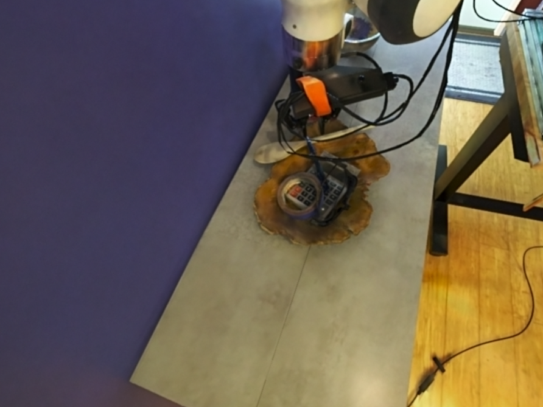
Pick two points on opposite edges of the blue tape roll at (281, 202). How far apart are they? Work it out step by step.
Real size: about 9.9 cm
Edge pixels: (293, 218), (302, 172)
Size in pixels = sqrt((302 - 293)^2 + (218 - 172)^2) = 47 px
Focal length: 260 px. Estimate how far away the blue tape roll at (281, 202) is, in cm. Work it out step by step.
Distance from the camera = focal length * real size / size in pixels = 260 * 9.9 / 47 = 54.8 cm
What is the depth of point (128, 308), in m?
0.395
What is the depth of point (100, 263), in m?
0.327
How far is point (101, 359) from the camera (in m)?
0.366
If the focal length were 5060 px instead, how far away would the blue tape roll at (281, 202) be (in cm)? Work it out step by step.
Distance from the camera = focal length * real size / size in pixels = 5060 * 9.9 / 47 = 1065.8 cm
